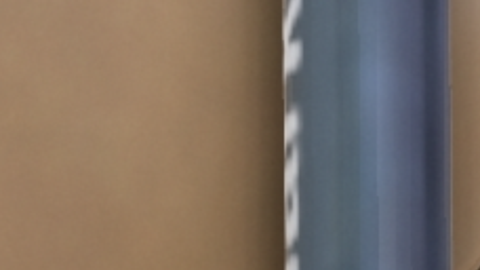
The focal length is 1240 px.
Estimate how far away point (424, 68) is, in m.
0.139
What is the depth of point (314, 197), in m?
0.138
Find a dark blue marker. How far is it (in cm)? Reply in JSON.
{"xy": [365, 144], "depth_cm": 13.6}
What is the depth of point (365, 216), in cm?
13.6
